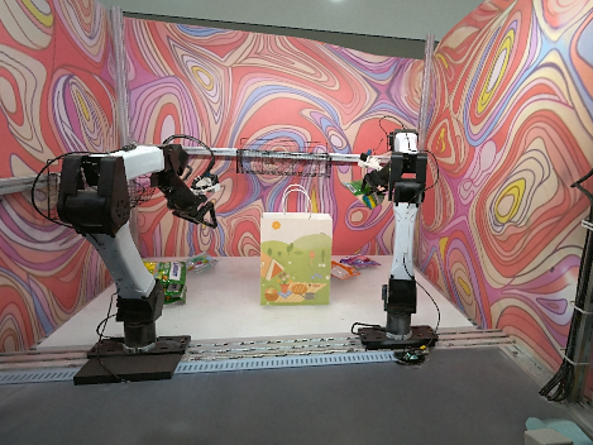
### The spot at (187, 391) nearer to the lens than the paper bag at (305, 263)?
yes

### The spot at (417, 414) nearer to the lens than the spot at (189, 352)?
yes

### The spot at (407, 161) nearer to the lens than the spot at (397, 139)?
yes

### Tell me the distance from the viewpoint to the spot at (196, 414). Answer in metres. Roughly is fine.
0.70

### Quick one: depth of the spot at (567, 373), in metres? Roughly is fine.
0.65

